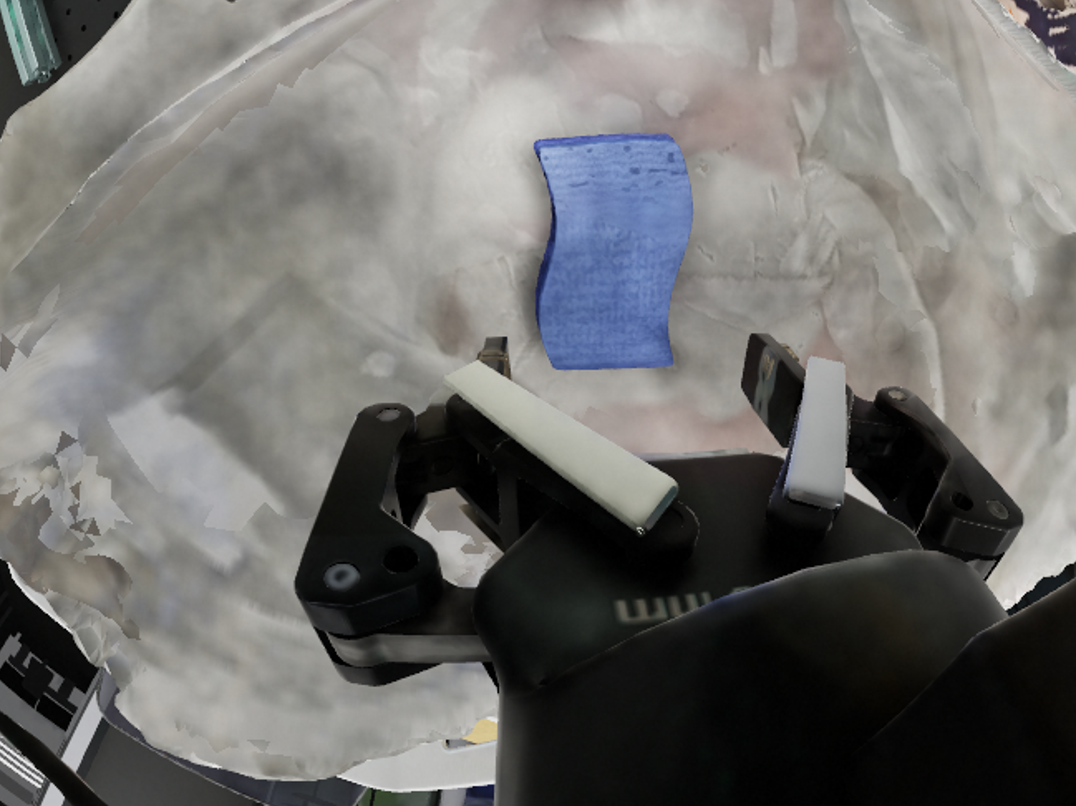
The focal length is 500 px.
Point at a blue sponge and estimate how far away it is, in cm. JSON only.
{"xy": [599, 233], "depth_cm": 21.4}
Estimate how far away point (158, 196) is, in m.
0.11
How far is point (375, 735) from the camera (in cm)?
8.3
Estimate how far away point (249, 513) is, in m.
0.13
